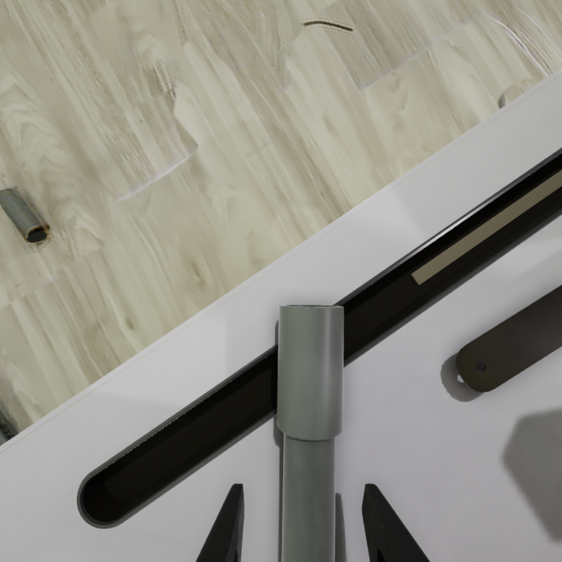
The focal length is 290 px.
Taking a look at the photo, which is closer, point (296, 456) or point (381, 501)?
point (381, 501)

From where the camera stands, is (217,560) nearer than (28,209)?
Yes

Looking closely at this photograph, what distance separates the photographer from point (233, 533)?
0.075 m

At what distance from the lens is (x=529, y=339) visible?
0.394 feet

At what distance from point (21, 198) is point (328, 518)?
0.514m

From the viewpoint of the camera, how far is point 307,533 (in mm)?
104

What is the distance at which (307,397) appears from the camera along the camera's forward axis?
104 millimetres

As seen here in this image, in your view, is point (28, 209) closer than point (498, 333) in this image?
No

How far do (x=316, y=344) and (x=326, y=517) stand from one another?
0.064 meters

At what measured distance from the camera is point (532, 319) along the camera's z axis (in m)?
0.121

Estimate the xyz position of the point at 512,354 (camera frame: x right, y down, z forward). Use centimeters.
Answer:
(9.7, 3.1, 12.0)

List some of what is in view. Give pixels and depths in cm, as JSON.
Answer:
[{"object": "dark flat blade", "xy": [534, 339], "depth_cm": 12.0}, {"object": "short gray pipe", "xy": [323, 377], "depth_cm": 10.4}]

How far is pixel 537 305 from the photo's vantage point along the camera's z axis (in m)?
0.121

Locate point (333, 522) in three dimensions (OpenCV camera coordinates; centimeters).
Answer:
(2.0, 9.2, 10.9)

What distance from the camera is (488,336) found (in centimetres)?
12.0

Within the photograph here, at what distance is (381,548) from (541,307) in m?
0.112

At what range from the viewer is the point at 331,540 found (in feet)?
0.351
